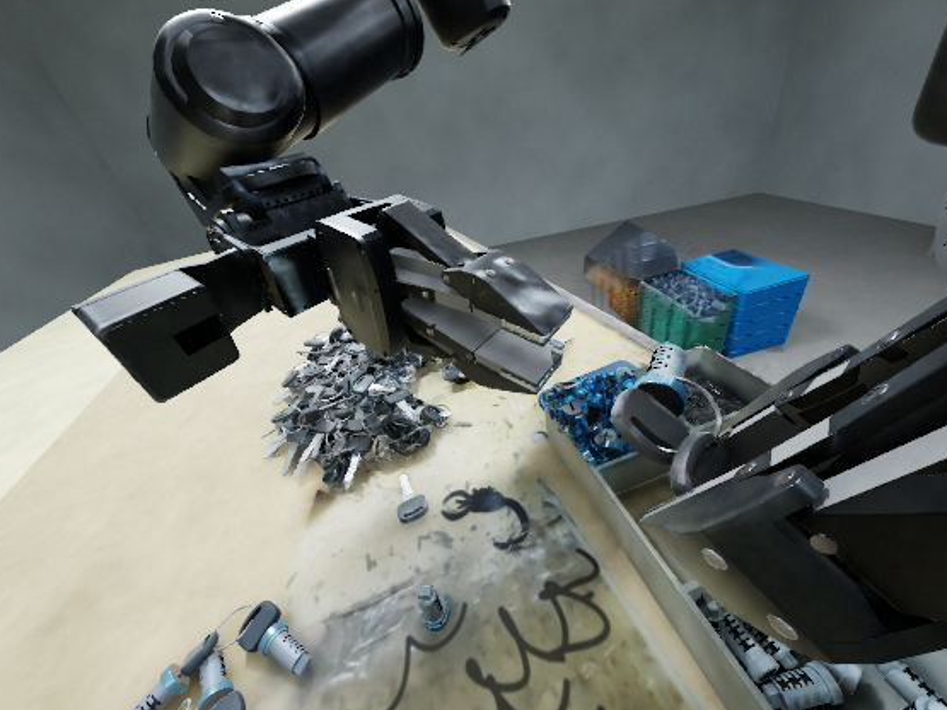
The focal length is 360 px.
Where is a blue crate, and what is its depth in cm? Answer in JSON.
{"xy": [765, 289], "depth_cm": 144.5}
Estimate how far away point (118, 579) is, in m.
0.294
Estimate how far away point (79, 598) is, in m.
0.286
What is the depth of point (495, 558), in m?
0.256
